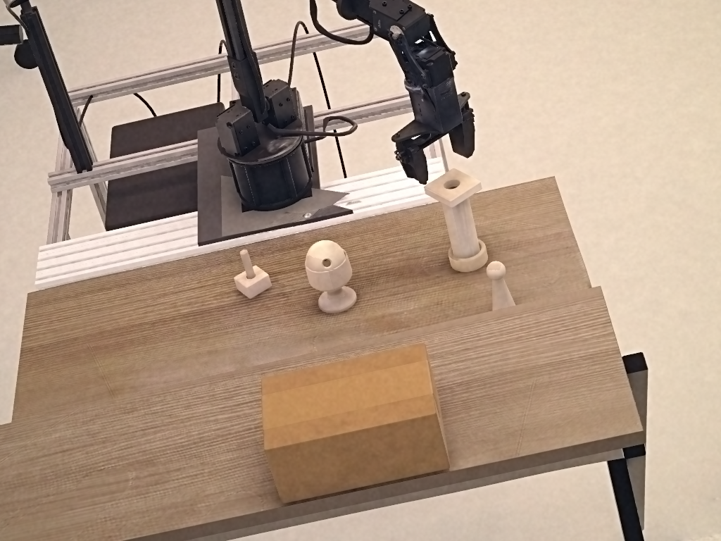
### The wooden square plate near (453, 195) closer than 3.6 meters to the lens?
yes

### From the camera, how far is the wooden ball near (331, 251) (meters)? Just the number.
2.00

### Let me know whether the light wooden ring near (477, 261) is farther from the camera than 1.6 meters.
yes

